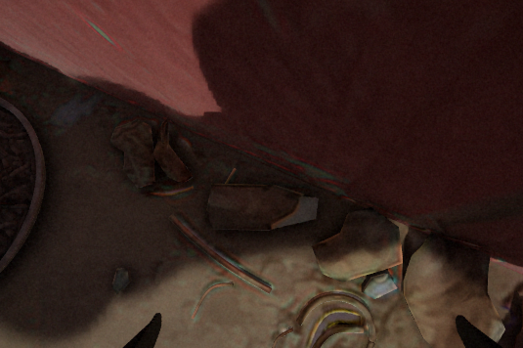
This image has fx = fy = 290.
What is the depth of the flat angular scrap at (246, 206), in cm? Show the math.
Physical size ≈ 7.3 cm
Endpoints: (207, 206), (316, 208)
Apparent size = √((316 - 207)² + (208 - 206)²) = 109 px
Distance from the camera = focal length × physical size / apparent size = 290 × 7.3 / 109 = 19.4 cm
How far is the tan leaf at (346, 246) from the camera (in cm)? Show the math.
Physical size ≈ 5.3 cm
Endpoints: (315, 256), (399, 231)
Apparent size = √((399 - 315)² + (256 - 231)²) = 88 px
Distance from the camera = focal length × physical size / apparent size = 290 × 5.3 / 88 = 17.5 cm
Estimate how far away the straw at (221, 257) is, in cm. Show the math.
Physical size ≈ 8.2 cm
Endpoints: (168, 218), (269, 294)
Apparent size = √((269 - 168)² + (294 - 218)²) = 126 px
Distance from the camera = focal length × physical size / apparent size = 290 × 8.2 / 126 = 18.9 cm
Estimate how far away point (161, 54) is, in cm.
11.9
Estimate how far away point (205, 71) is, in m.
0.117
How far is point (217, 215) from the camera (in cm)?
19.2
